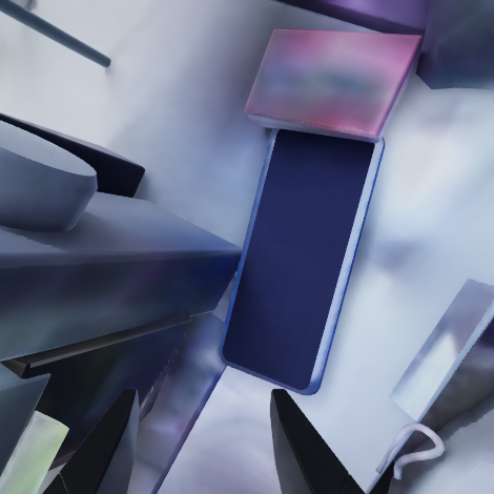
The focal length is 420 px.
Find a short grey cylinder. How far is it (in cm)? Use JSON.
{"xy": [48, 181], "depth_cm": 15.6}
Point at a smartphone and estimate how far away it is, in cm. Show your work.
Position in the image: (306, 225)
Edge pixels: (267, 381), (328, 135)
Apparent size = √((328 - 267)² + (381 - 135)²) = 253 px
True size ≈ 16.9 cm
Distance from the camera = focal length · true size / apparent size = 420 · 16.9 / 253 = 28.1 cm
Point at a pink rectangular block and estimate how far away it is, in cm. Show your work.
Position in the image: (346, 93)
Edge pixels: (258, 69), (404, 90)
Apparent size = √((404 - 258)² + (90 - 69)²) = 148 px
True size ≈ 8.8 cm
Distance from the camera = focal length · true size / apparent size = 420 · 8.8 / 148 = 25.0 cm
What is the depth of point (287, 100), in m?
0.258
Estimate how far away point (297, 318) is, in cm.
27.6
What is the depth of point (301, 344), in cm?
27.5
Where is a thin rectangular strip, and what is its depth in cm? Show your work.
Position in the image: (454, 340)
Edge pixels: (402, 408), (481, 282)
Apparent size = √((481 - 402)² + (408 - 282)²) = 149 px
True size ≈ 8.8 cm
Distance from the camera = focal length · true size / apparent size = 420 · 8.8 / 149 = 24.8 cm
